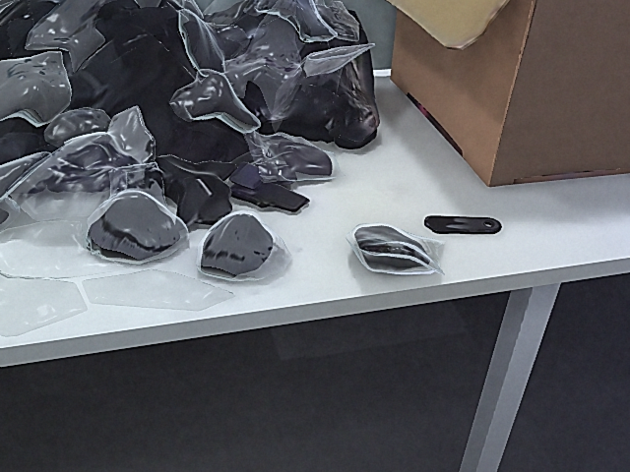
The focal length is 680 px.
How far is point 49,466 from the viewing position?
55.23 inches

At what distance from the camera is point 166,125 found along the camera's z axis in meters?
0.877

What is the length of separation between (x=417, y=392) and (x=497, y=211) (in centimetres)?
82.4

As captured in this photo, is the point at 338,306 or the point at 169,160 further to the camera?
the point at 169,160

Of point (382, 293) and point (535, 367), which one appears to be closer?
point (382, 293)

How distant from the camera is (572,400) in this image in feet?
5.324

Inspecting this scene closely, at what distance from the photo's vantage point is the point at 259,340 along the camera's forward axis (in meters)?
1.730

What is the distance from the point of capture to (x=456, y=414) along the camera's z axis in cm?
157.0

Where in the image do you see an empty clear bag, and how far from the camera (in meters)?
(58,251), 0.750 meters

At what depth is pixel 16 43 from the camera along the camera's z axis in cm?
89.2

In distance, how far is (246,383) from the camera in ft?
5.286

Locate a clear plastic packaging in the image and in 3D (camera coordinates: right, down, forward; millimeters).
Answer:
[195, 100], at (-155, -176, 889)

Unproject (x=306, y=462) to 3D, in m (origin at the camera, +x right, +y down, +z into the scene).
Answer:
(-0.018, 0.478, 1.443)

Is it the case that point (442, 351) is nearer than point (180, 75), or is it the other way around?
point (180, 75)

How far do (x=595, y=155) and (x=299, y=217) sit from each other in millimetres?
438

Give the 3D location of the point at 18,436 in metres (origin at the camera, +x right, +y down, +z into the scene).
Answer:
(-0.632, 0.427, 1.459)

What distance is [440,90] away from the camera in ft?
3.480

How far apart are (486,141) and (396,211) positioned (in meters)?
0.169

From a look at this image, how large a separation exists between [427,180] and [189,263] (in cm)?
36.5
